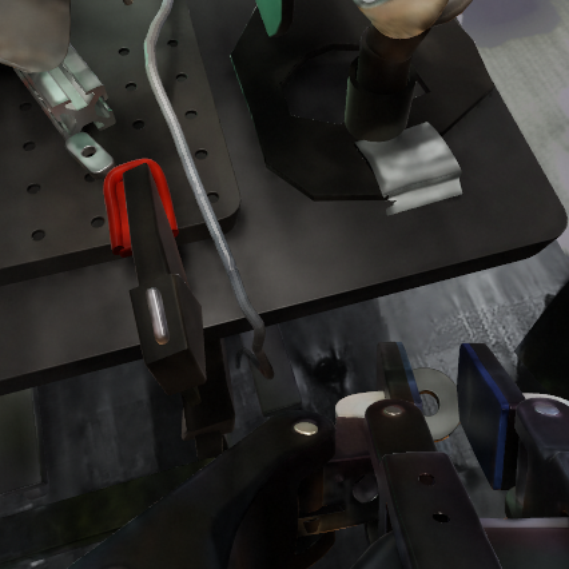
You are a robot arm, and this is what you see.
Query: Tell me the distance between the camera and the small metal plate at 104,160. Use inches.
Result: 11.0
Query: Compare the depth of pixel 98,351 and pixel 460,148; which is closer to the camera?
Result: pixel 98,351
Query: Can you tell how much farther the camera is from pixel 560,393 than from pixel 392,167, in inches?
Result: 30.1
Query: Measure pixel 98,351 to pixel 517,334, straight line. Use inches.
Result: 41.0
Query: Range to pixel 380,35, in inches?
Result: 9.7
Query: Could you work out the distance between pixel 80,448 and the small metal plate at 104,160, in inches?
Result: 35.9
